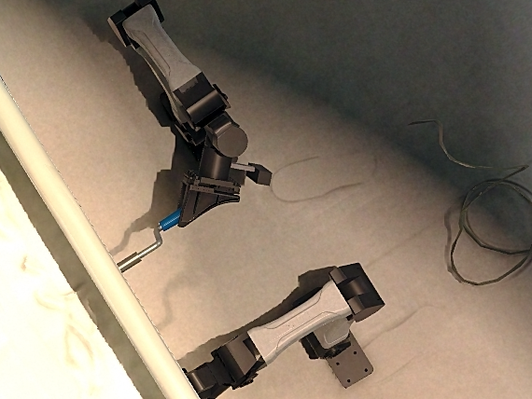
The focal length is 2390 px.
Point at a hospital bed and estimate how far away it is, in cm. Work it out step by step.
Pixel: (59, 194)
Opposite edges: (62, 230), (86, 215)
Size in pixels = √((86 − 62)² + (230 − 215)²) = 28 px
Physical size ≈ 4.7 cm
Distance from the camera = focal length × physical size / size in pixels = 2390 × 4.7 / 28 = 401.2 cm
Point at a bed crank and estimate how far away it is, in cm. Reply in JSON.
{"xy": [130, 261], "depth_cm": 432.1}
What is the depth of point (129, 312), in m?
3.892
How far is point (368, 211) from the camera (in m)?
4.755
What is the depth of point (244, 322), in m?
4.720
